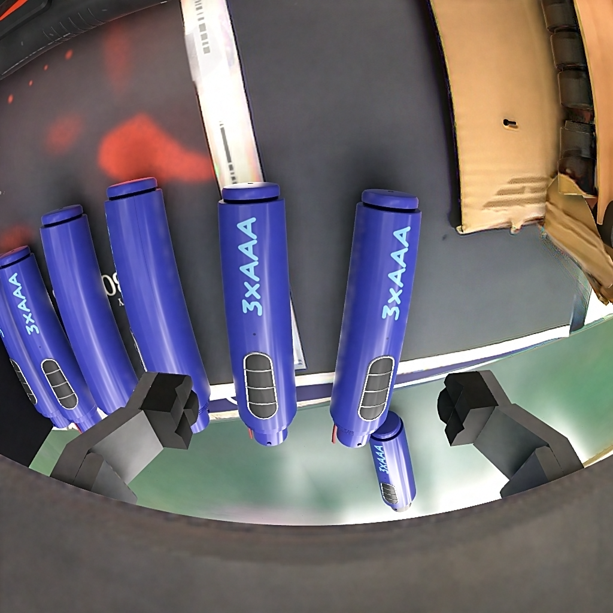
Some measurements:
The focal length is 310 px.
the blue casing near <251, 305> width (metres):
0.034
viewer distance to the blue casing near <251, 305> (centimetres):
14.6
